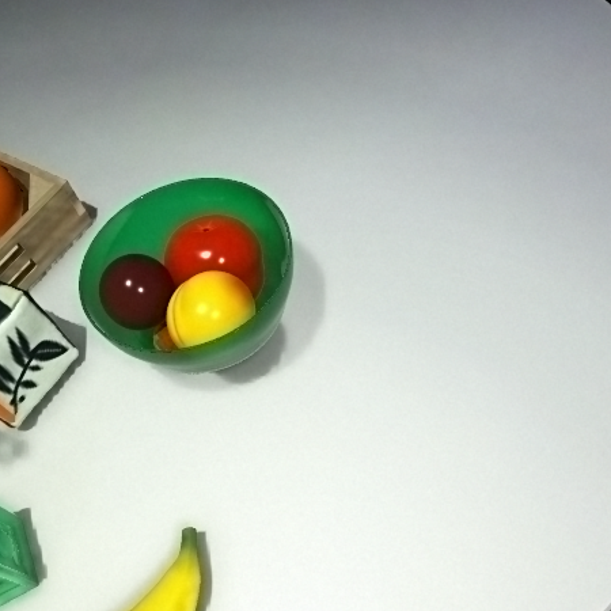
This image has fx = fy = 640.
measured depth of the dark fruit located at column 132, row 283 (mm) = 440
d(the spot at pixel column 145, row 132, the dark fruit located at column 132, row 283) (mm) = 278
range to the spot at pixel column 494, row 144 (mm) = 584
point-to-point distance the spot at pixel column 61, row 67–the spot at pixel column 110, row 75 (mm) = 68
